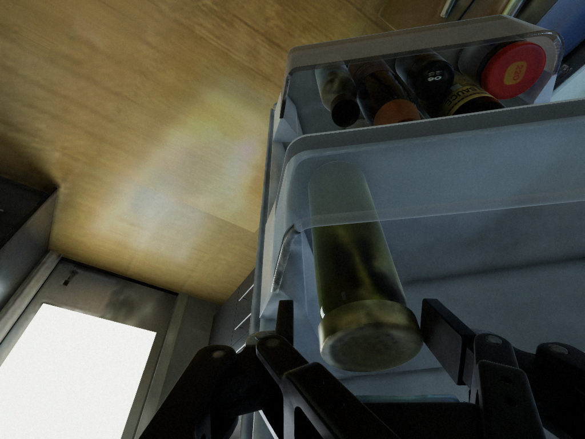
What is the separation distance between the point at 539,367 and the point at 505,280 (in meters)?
0.269

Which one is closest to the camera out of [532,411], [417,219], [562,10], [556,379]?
[532,411]

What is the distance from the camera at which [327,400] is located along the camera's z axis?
79mm

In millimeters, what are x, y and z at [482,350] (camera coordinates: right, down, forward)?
(64, 44, 105)

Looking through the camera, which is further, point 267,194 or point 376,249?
point 267,194

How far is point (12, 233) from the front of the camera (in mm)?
1470

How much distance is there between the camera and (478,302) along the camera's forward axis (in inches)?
12.68

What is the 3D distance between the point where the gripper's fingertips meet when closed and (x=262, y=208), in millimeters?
192

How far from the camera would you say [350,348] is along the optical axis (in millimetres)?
153

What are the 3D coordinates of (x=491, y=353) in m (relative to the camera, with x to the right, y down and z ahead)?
(0.066, 0.045, 0.104)

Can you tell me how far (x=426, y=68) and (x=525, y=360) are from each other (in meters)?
0.358

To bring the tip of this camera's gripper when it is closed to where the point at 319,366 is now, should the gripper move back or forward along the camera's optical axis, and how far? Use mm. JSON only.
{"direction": "back", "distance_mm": 72}

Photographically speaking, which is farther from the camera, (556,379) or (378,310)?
(378,310)

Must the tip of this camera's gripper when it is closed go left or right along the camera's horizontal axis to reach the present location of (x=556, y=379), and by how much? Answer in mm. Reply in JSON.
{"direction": "right", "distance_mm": 54}

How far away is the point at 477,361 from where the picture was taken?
100 millimetres

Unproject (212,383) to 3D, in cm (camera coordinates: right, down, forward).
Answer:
(-2.4, 4.9, 9.2)

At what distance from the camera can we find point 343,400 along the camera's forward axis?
78mm

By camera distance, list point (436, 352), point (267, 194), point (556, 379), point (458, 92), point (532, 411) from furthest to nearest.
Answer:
point (458, 92) > point (267, 194) > point (436, 352) > point (556, 379) > point (532, 411)

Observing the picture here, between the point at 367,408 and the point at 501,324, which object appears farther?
the point at 501,324

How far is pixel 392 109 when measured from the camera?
306 mm

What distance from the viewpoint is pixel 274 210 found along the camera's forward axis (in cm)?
27.1

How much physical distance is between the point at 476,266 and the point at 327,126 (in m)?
0.308

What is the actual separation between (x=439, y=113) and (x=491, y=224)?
0.185 metres

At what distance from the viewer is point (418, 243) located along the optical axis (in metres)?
0.314

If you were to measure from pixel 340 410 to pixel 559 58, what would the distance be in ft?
1.561

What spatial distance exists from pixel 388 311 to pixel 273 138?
328mm

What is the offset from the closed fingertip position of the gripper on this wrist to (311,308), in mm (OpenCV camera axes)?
(-18, 21, 81)
